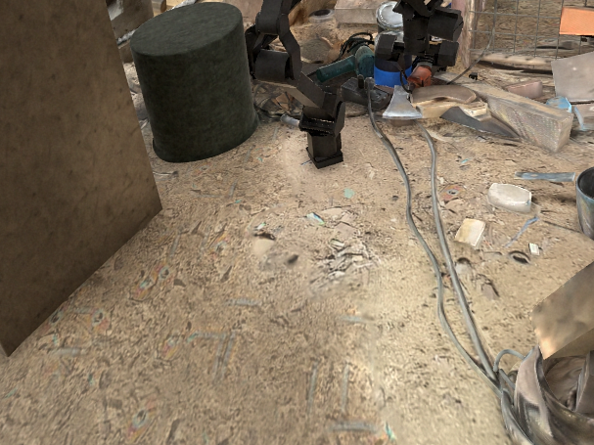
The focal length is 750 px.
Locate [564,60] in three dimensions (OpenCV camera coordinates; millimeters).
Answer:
(623, -379, 1754)

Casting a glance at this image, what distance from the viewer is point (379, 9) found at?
1986 millimetres

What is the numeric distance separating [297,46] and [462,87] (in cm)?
55.6

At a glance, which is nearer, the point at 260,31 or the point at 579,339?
the point at 579,339

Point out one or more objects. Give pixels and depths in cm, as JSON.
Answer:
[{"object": "large dark green cylinder", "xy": [189, 73], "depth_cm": 156.6}, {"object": "orange block", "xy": [587, 17], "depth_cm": 171.8}, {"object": "dark blade", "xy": [493, 124], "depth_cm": 167.8}, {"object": "pale stone", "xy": [498, 197], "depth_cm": 148.7}]

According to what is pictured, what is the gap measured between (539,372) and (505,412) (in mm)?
83

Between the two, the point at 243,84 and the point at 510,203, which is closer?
the point at 510,203

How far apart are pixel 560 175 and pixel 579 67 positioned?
455 mm

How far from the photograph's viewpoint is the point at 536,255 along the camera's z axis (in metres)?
1.356

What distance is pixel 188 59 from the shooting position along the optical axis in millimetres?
1540

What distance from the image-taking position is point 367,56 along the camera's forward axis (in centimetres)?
190.5

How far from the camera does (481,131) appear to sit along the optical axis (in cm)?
167.0

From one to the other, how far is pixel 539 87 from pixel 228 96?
76.1 cm

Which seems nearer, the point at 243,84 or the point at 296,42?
the point at 296,42

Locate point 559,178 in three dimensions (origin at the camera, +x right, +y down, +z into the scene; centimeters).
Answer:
(48.8, -8.2, 139.9)

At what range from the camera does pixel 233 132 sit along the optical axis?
5.663ft

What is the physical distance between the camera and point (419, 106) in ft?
5.615

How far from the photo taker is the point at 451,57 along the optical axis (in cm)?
169.8
